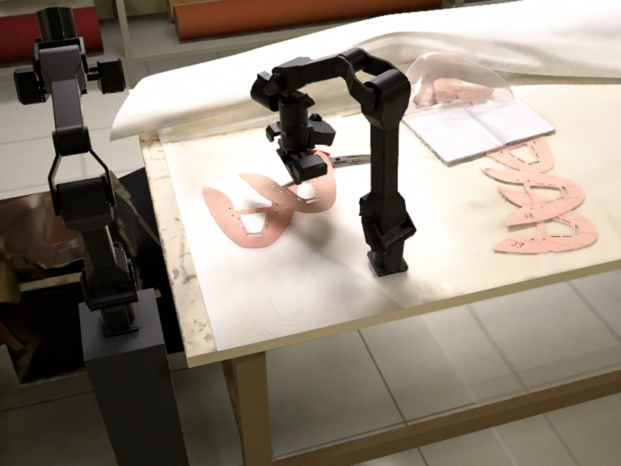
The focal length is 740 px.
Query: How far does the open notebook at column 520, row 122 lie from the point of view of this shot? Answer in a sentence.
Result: The open notebook at column 520, row 122 sits about 181 cm away.
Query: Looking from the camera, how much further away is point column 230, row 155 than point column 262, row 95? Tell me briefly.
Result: Looks like 24 cm.
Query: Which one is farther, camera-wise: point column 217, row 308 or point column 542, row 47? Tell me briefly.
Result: point column 542, row 47
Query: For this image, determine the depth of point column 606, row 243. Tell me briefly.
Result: 151 cm or so.
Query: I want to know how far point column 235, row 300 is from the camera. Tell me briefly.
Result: 139 cm from the camera.
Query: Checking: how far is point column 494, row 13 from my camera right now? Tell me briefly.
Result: 194 cm, roughly.
